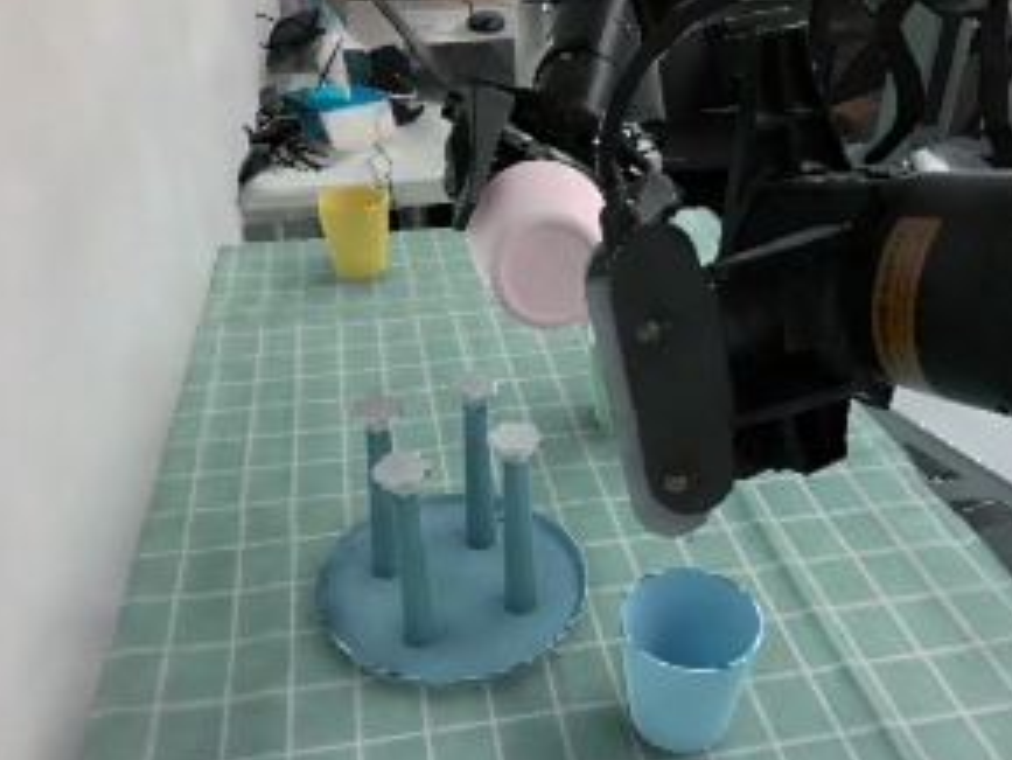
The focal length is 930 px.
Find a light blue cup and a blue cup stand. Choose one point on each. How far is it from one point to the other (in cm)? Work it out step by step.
Light blue cup: at (709, 621), depth ≈ 53.9 cm
Blue cup stand: at (527, 586), depth ≈ 59.9 cm
Offset across the image ≈ 10.7 cm
Depth offset = 59.9 - 53.9 = 6.0 cm
Distance = √(offset across the image² + depth offset²) = √(10.7² + 6.0²) = 12.3 cm
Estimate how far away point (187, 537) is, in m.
0.678
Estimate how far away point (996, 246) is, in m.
0.208
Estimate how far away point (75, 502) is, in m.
0.564
